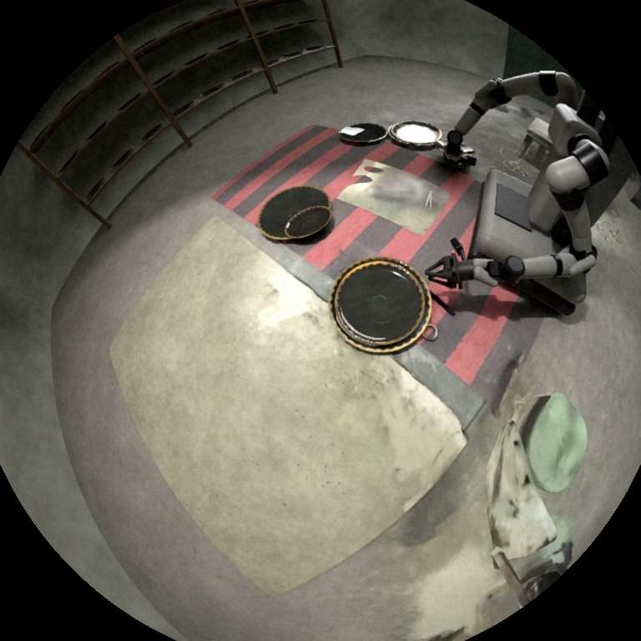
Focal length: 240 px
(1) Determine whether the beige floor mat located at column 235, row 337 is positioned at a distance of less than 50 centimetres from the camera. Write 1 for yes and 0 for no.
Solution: 0
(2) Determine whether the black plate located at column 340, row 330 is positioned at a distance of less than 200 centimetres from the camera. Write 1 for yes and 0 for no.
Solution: 1
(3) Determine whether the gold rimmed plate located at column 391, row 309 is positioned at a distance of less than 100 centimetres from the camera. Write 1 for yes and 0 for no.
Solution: 1
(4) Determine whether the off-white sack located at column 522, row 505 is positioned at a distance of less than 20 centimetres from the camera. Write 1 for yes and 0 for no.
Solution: 0
